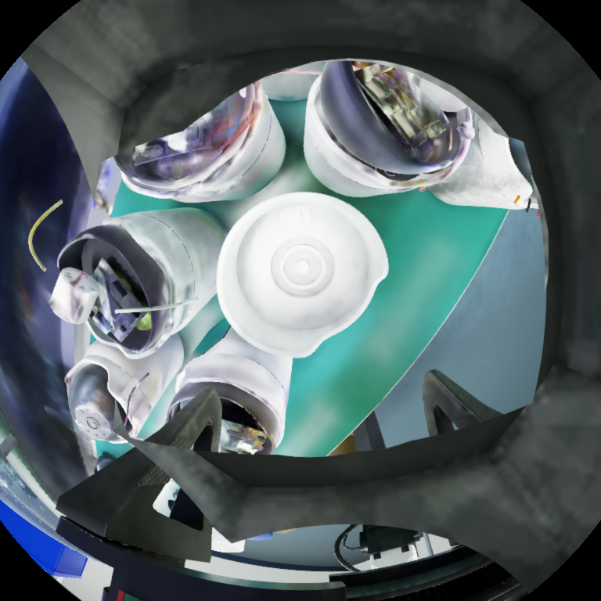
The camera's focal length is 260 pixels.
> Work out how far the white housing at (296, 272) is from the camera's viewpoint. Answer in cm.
15.7 centimetres
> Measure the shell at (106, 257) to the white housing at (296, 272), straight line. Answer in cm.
11.2 centimetres
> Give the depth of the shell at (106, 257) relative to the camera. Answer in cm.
10.8 centimetres
